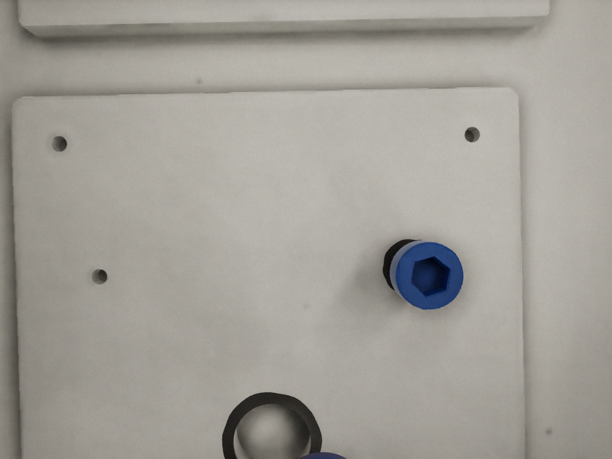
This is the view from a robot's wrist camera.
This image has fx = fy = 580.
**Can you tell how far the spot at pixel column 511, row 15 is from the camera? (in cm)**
12.8 cm

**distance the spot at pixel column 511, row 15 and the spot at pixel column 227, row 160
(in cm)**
7.0 cm

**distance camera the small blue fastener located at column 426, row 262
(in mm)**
114 mm

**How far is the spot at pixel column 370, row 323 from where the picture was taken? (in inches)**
5.0 in

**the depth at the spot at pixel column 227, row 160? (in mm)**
127 mm

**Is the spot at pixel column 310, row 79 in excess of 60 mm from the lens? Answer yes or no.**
yes

